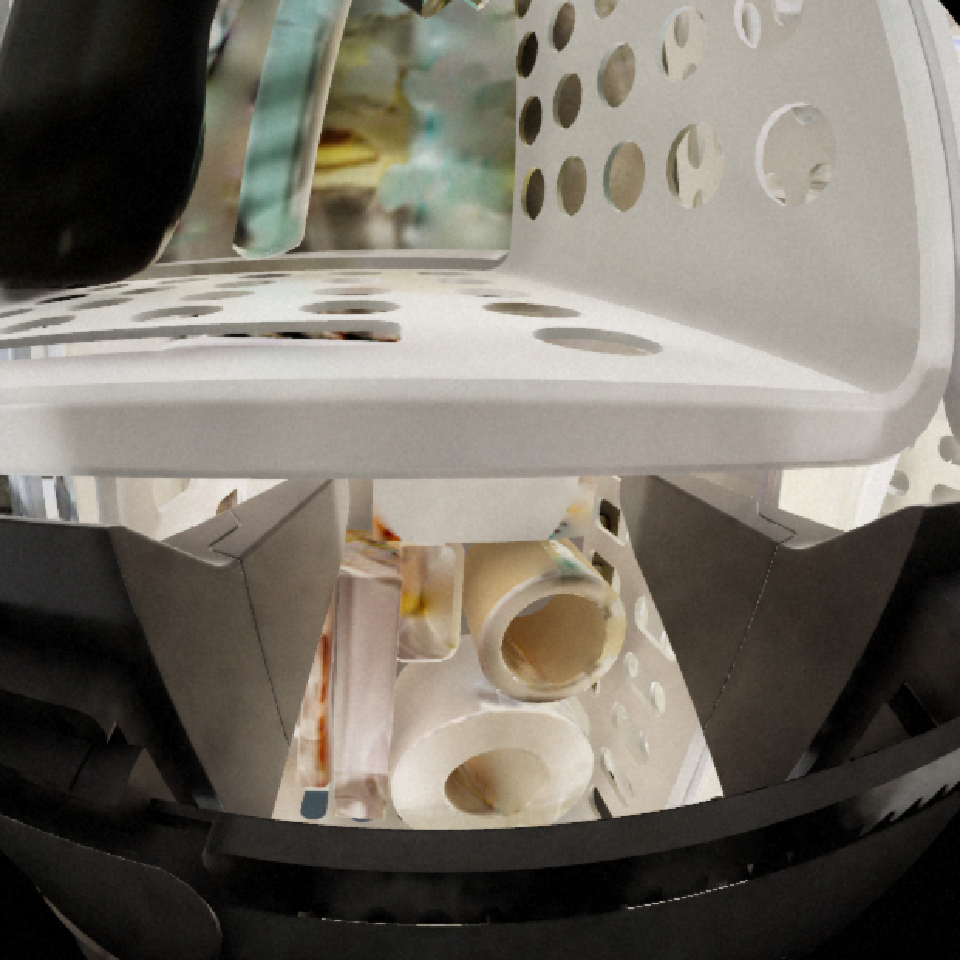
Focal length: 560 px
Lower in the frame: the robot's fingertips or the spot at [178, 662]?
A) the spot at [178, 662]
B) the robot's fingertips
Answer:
A
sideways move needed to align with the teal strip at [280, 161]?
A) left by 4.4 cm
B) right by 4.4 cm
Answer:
A
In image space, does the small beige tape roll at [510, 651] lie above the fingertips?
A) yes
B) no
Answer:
B
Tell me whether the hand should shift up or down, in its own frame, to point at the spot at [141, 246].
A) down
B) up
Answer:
B
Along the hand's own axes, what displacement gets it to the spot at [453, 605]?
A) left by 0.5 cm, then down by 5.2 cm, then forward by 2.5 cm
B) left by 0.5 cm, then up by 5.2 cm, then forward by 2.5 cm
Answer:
A
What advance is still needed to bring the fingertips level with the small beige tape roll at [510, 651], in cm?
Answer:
1.3 cm.
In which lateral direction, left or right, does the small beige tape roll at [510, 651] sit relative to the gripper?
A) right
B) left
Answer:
A
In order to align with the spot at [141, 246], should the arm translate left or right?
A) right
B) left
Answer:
B
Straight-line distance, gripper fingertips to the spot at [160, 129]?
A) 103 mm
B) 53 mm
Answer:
A
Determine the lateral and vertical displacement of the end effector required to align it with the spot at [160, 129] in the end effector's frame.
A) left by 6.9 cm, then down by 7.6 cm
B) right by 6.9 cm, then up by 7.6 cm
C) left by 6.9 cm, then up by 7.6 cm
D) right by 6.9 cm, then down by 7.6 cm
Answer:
C
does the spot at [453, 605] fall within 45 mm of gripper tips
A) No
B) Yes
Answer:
A
